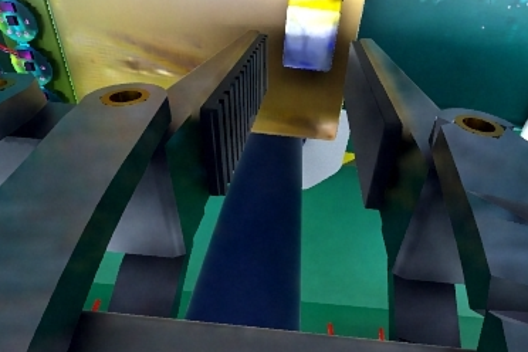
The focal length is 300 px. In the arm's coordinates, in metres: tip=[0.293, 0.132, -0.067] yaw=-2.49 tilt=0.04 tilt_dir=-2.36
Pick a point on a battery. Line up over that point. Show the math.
Battery: pixel (305, 37)
Where the gripper would land: (306, 56)
Gap right in the image ≈ -0.001 m
Gap up in the image ≈ 0.007 m
Image right, in the arm's axes = (cos(yaw), sin(yaw)) = (cos(-2.49), sin(-2.49)) = (-0.795, -0.606)
Image up, in the arm's axes = (-sin(yaw), cos(yaw)) = (0.606, -0.795)
Move = gap right * image right + gap up * image up = -0.001 * (-0.795, -0.606) + 0.007 * (0.606, -0.795) = (0.005, -0.005) m
Goal = tip + move = (0.293, 0.132) + (0.005, -0.005) = (0.298, 0.127) m
Distance to move = sqrt(0.005^2 + (-0.005)^2) = 0.007 m
Lined up before moving (within 0.02 m)? 0.007 < 0.02, so yes
